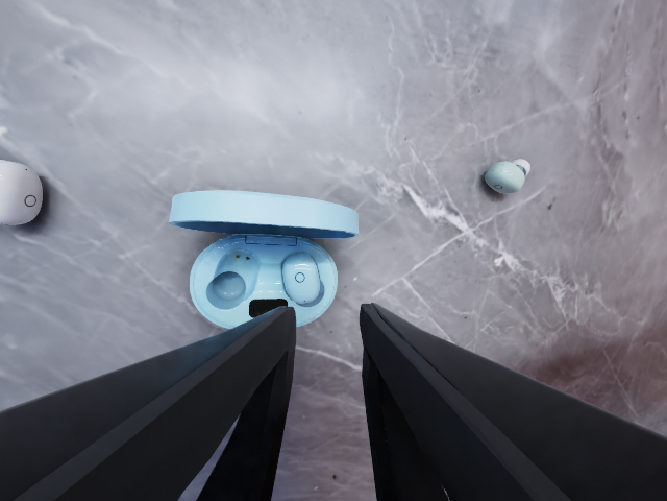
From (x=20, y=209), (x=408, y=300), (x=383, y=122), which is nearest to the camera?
(x=20, y=209)

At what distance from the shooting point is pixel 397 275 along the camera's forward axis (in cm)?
13.5

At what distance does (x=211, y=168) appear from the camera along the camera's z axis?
0.101m

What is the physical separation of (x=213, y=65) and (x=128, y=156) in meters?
0.050

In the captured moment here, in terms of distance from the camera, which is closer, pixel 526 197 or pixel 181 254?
pixel 181 254

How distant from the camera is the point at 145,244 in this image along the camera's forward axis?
9.9cm

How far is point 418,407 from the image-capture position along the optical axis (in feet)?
0.092

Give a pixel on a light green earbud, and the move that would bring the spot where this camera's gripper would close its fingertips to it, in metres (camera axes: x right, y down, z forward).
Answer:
(502,181), offset (0.096, -0.063, 0.053)

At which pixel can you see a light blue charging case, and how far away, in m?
[248, 272], 0.101 m

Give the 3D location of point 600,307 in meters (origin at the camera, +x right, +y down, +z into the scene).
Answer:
(0.222, 0.047, 0.194)

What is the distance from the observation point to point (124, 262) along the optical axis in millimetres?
98

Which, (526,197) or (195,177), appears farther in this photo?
(526,197)

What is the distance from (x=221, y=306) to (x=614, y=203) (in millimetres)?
280

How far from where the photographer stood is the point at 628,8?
152mm

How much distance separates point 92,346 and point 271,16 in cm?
15.9

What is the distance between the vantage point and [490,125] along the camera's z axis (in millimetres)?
137

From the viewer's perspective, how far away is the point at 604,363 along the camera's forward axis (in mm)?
209

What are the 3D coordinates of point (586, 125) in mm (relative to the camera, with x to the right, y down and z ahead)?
(171, -84, 158)

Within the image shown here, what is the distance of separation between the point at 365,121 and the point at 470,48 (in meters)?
0.073

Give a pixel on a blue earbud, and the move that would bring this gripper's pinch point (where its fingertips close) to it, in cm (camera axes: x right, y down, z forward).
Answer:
(306, 280), offset (-0.9, -1.2, 1.8)
